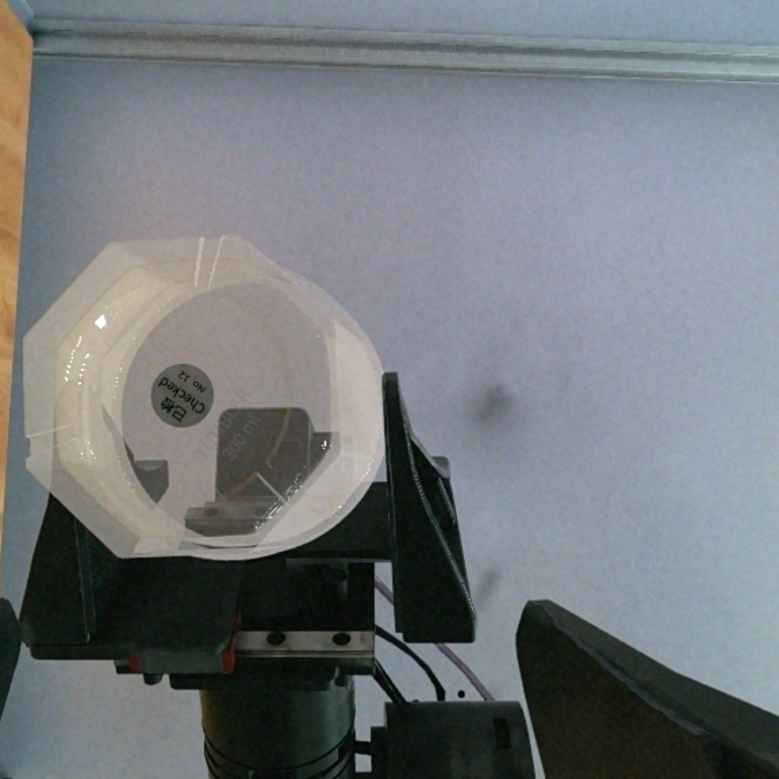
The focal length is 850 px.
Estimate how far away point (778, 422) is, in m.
0.847
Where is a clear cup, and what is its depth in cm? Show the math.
Pixel: (164, 459)
Endpoints: (200, 236), (206, 558)
Span in pixels = sqrt((206 - 200)**2 + (558 - 236)**2) = 322 px
Physical span ~ 6.3 cm
Depth = focal length * physical span / span in pixels = 850 * 6.3 / 322 = 16.6 cm
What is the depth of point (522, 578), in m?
0.838
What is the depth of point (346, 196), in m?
0.863
